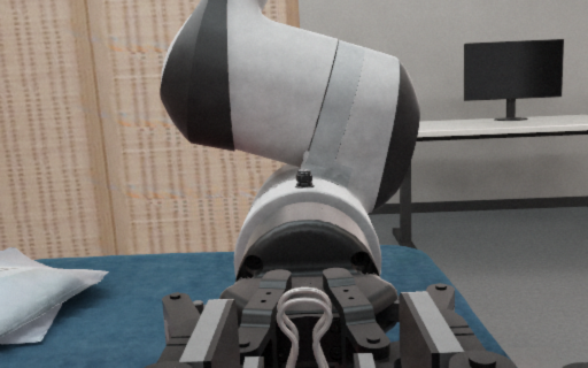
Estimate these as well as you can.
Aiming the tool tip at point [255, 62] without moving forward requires 1.4 inches left and 3.0 inches up.
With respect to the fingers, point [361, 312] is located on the right.
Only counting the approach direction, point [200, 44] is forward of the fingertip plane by 9.4 inches.
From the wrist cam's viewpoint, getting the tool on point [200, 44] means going up.
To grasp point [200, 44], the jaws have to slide left.
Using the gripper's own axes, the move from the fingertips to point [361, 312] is 0.7 inches right, 1.0 inches down and 3.0 inches forward.
